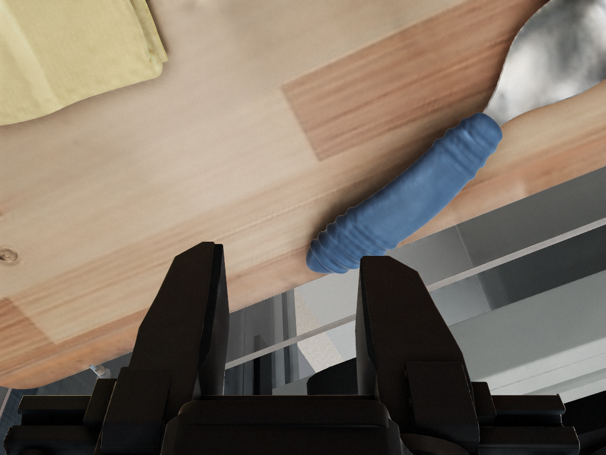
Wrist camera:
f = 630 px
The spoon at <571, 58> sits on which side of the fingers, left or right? Right for the spoon at <571, 58>.
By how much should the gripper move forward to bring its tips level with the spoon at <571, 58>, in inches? The spoon at <571, 58>: 2.9 inches.
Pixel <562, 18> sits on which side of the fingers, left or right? Right, judging by the image.
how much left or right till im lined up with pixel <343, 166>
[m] 0.016 metres right to line up with pixel <343, 166>.
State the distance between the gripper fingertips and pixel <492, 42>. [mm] Estimated at 101 millimetres.
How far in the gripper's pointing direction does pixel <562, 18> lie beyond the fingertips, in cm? 7.3 centimetres more.
